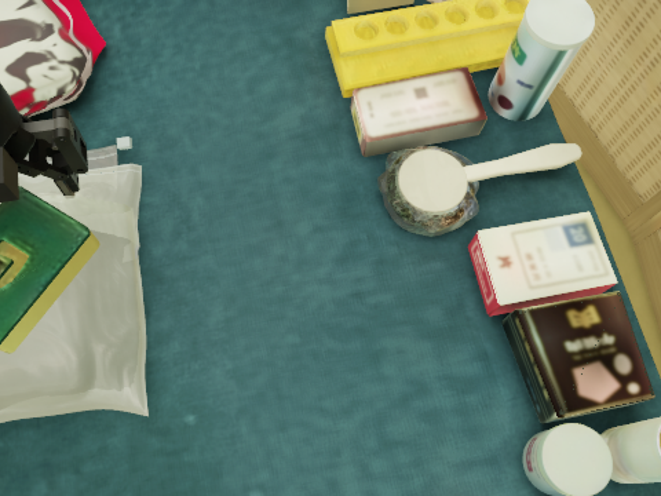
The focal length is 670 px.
**Question:** Give me the range from the camera to the black box near column 548, row 350. I need it in centimeters.
**Answer:** around 55.0 cm

**Question:** Can you tell how far the white canister near column 522, row 62 is from the camera in centimeters?
**Answer:** around 60.3 cm

**Question:** Distance between the black box near column 548, row 350 and the white canister near column 522, row 62 please
I need it in centimeters.
**Answer:** around 25.2 cm

**Question:** How far is the white handled utensil near column 427, row 178 from point column 207, row 444 in centimeters?
**Answer:** around 30.1 cm

**Question:** Let me check the distance from point column 218, row 416 to point column 412, row 188. I need it in centimeters.
**Answer:** around 26.2 cm

**Question:** What's the depth of the white handled utensil near column 427, row 178 in this frame in centimeters?
**Answer:** around 61.3 cm

**Question:** Let me know the depth of point column 506, row 382. I need it in centimeters.
**Answer:** around 58.4 cm

**Question:** please estimate depth for point column 412, row 188
I need it in centimeters.
**Answer:** around 60.9 cm

